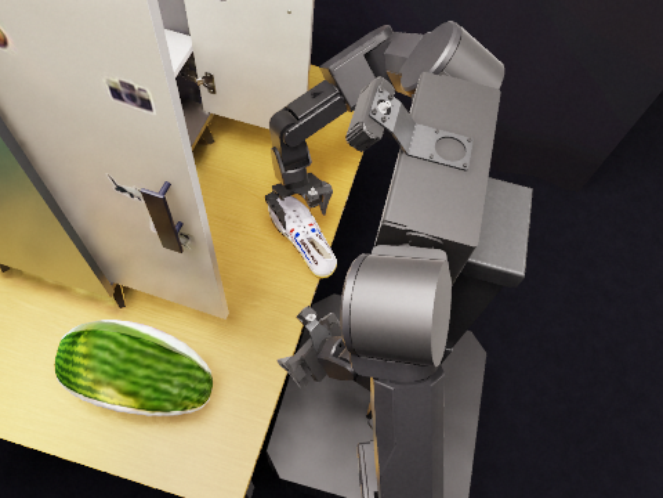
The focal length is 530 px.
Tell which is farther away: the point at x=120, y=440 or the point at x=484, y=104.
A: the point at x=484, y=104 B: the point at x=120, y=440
B

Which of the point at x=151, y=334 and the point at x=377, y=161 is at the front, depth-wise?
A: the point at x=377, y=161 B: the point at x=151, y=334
B

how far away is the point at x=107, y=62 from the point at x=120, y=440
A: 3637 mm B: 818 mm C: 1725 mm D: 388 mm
B

